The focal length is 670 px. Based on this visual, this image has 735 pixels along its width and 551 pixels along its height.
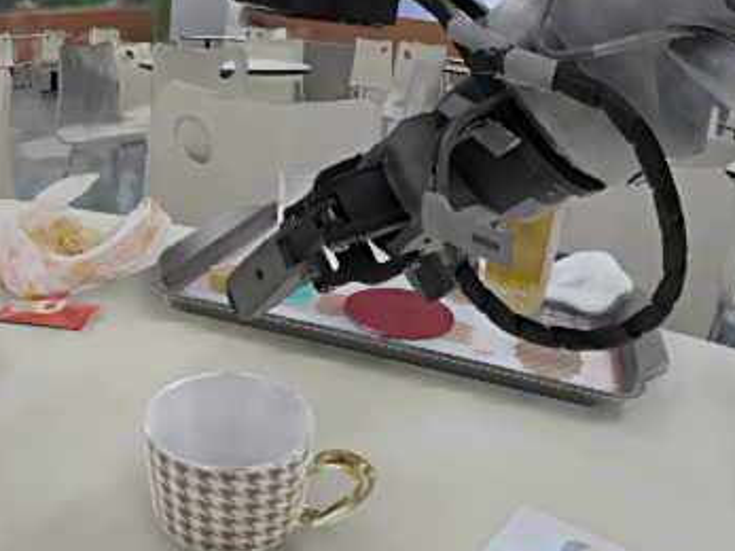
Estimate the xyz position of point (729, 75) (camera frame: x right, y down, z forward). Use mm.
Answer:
(83, -47, 135)

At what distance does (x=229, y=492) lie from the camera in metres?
0.26

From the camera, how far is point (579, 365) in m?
0.51

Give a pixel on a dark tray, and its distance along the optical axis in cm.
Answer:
(189, 268), 57.4 cm

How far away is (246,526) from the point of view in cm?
27.5

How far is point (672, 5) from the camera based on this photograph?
14.7 centimetres

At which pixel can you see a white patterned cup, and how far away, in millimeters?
[214, 427], 338 millimeters

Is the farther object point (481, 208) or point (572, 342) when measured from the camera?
point (481, 208)

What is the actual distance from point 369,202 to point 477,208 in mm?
38

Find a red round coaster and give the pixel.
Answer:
(375,314)

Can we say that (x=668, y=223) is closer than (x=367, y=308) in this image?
Yes

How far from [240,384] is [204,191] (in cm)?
69.0

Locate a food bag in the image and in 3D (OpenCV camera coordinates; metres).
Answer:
(32,263), at (-0.267, -0.015, 0.493)

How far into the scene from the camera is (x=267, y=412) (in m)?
0.33

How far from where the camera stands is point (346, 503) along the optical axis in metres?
0.29

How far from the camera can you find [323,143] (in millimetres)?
922

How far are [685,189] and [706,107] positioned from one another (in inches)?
28.82

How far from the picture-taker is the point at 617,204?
0.87 metres

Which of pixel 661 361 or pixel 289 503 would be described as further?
pixel 661 361

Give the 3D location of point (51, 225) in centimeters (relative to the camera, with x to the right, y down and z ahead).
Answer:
(-29.1, -5.2, 57.5)

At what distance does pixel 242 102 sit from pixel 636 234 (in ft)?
1.91
